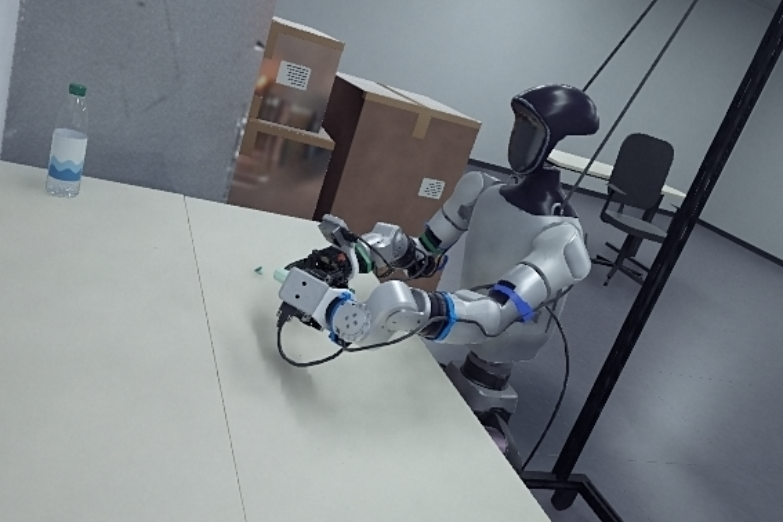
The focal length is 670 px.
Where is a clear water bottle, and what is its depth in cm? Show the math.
Position in the image: (73, 149)
Edge pixels: (60, 197), (76, 95)
Apparent size = √((76 - 60)² + (197 - 95)²) = 103 px
Physical size ≈ 20.5 cm
Depth = focal length · physical size / apparent size = 670 · 20.5 / 103 = 133.3 cm
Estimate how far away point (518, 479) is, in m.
0.91
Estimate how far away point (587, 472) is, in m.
2.47
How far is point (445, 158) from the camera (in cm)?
249.3
